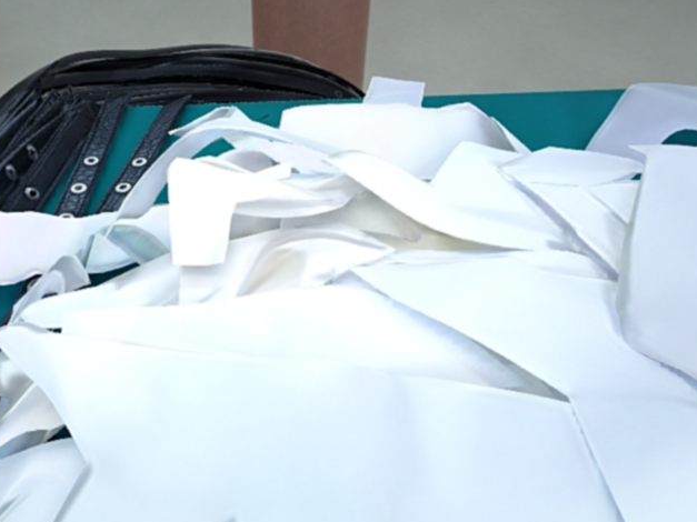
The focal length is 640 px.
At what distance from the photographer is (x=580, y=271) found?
23.2cm

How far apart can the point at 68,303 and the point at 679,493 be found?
0.673 feet

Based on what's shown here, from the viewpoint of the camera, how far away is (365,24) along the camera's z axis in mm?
921

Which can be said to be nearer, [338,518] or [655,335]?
[338,518]

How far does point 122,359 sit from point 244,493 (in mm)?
62

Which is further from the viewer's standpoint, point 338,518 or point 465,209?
point 465,209

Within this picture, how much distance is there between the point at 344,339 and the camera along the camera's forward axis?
206 mm

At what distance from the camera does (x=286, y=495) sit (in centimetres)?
16.7

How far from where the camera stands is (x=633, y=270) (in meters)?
0.22

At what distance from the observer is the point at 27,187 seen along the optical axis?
379 mm

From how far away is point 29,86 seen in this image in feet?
1.52

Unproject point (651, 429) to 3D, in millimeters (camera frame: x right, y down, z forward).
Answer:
(71, 40, 170)

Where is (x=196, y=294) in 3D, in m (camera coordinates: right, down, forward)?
(-0.056, 0.012, 0.230)

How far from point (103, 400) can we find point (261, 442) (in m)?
0.05

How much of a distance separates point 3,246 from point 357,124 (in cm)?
20.2

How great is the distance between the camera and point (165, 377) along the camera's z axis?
0.646ft

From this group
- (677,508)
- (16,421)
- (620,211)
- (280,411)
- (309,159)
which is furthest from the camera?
(309,159)
